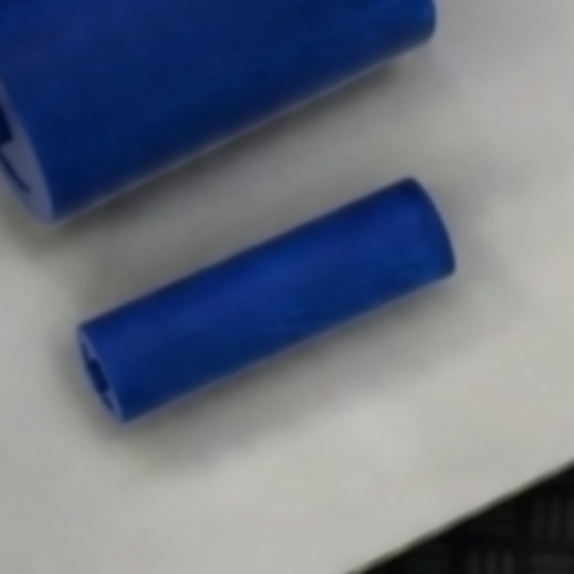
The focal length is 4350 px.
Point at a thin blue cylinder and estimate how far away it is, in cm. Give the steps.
Location: (194, 317)
Endpoints: (88, 380), (442, 218)
Size in pixels = sqrt((442 - 88)^2 + (380 - 218)^2) = 389 px
Actual size: about 5.2 cm
Depth = focal length * actual size / size in pixels = 4350 * 5.2 / 389 = 58.1 cm
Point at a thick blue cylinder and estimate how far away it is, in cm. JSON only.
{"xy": [115, 38], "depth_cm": 56.3}
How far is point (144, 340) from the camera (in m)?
0.57
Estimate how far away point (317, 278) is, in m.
0.58
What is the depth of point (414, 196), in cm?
58.3
